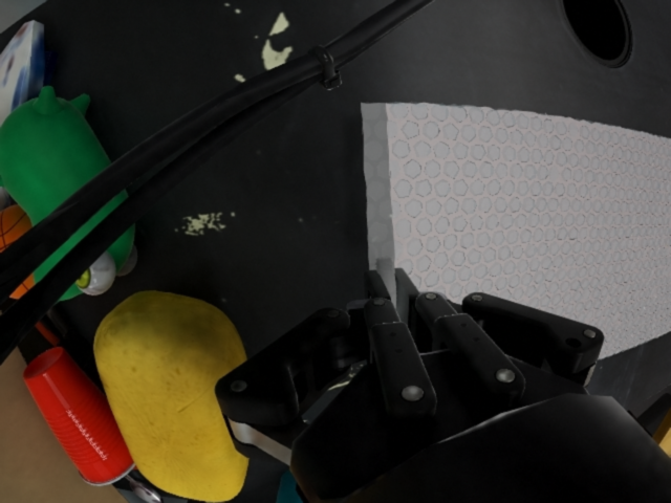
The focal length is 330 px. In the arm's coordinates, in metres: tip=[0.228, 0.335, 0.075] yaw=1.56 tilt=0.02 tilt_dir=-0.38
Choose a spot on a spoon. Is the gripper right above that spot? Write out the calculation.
Spoon: pixel (145, 491)
Spot straight below the gripper: (375, 269)
Offset right in the picture: about -0.252 m
Offset up in the picture: about -0.251 m
Picture right, in the arm's axes = (cos(yaw), sin(yaw)) = (cos(1.56), sin(1.56)) = (0.011, 1.000)
Picture up, in the arm's axes = (-sin(yaw), cos(yaw)) = (-1.000, 0.011)
Move = offset right * picture right + offset up * picture up = -0.252 * (0.011, 1.000) + (-0.251) * (-1.000, 0.011) = (0.248, -0.255) m
Goal = tip + move = (0.228, 0.335) + (0.248, -0.255) = (0.476, 0.080) m
Length of the move = sqrt(0.248^2 + (-0.255)^2) = 0.356 m
Lined up (within 0.02 m)? 0.356 >= 0.02, so no
